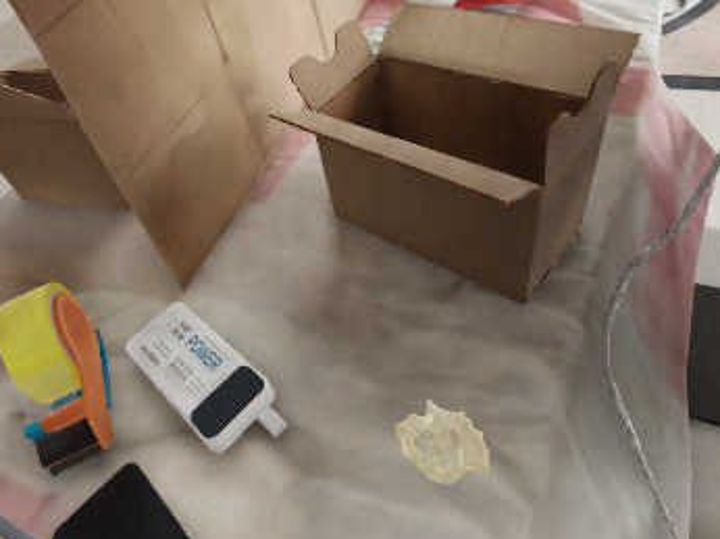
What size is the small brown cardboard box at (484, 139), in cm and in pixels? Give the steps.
Real span: about 25.6 cm
Edge pixels: (293, 82), (594, 173)
Apparent span = sqrt((594 - 293)^2 + (173 - 82)^2) = 314 px
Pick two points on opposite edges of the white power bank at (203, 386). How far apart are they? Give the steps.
Real span: about 6.8 cm
Edge pixels: (176, 410), (239, 356)
Apparent span = sqrt((239 - 176)^2 + (410 - 356)^2) = 83 px
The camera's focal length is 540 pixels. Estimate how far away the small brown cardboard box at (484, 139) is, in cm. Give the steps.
Depth = focal length * real span / apparent span = 540 * 25.6 / 314 = 44.0 cm
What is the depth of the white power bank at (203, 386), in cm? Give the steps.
Depth = focal length * real span / apparent span = 540 * 6.8 / 83 = 44.2 cm
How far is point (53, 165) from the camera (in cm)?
67.4
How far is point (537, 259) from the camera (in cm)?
42.4
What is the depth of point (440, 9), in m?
0.484
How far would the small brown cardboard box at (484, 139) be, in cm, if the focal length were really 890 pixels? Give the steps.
Depth = focal length * real span / apparent span = 890 * 25.6 / 314 = 72.6 cm
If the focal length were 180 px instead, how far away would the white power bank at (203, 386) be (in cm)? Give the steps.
Depth = focal length * real span / apparent span = 180 * 6.8 / 83 = 14.7 cm
